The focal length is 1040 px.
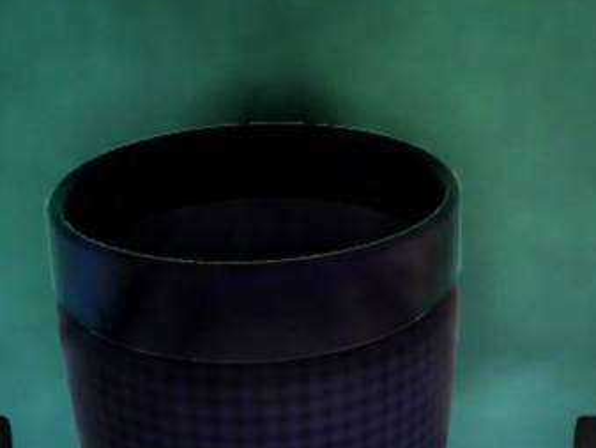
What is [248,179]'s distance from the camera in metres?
0.109

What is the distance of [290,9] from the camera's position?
4.09 inches

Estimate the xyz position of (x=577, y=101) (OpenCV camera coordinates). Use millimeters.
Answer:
(29, -13, 107)

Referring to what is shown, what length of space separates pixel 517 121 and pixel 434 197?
1.8 cm

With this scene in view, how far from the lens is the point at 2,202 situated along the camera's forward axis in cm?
11.4

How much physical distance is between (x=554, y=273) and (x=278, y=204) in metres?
0.032

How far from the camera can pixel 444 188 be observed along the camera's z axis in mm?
91

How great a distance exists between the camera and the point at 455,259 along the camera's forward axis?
8.7cm

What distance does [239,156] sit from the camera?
0.354 feet

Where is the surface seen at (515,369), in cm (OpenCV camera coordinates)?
(2.5, 1.7, 11.9)

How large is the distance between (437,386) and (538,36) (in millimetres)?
38

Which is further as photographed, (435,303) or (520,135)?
(520,135)

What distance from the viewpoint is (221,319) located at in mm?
77

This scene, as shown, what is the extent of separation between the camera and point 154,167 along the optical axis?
0.105 m

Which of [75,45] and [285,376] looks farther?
[75,45]

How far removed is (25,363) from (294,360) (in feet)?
0.174
